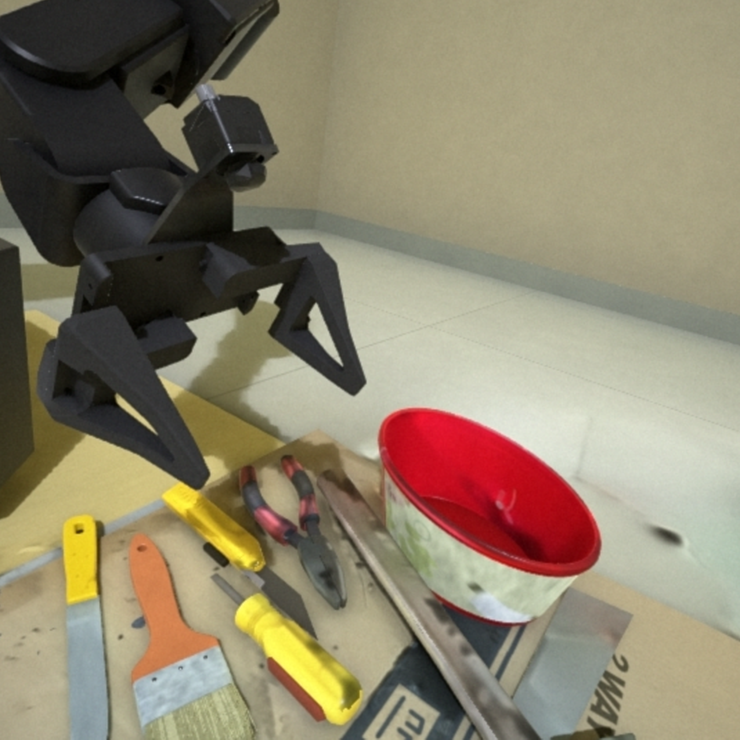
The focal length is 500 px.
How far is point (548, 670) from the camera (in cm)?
39.5
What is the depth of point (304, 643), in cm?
35.4
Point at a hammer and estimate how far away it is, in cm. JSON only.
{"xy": [490, 708], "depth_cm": 32.9}
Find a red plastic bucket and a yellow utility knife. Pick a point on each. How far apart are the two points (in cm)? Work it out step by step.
Red plastic bucket: pixel (470, 520), depth ~ 55.5 cm
Yellow utility knife: pixel (179, 498), depth ~ 48.6 cm
Difference in the image plane ~ 29.4 cm
Depth difference = 55.5 - 48.6 = 6.9 cm
Total distance = sqrt(difference in the image plane**2 + depth difference**2) = sqrt(29.4**2 + 6.9**2) = 30.2 cm
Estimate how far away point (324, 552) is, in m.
0.457
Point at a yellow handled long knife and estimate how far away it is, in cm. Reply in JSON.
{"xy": [78, 577], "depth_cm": 39.2}
